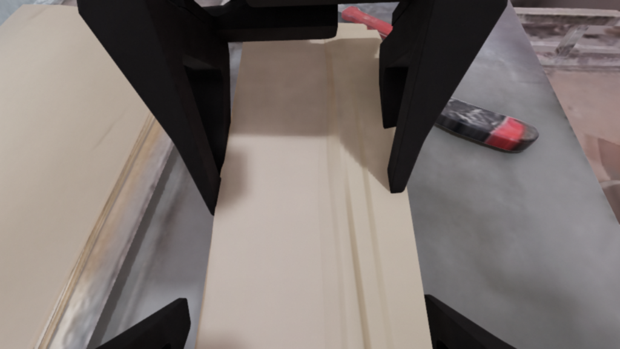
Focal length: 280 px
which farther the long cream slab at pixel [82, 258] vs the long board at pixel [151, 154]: long board
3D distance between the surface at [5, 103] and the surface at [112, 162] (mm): 156
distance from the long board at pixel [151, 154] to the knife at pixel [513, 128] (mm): 368
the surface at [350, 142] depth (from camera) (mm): 119
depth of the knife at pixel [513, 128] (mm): 294
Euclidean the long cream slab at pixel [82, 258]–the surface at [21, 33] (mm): 323
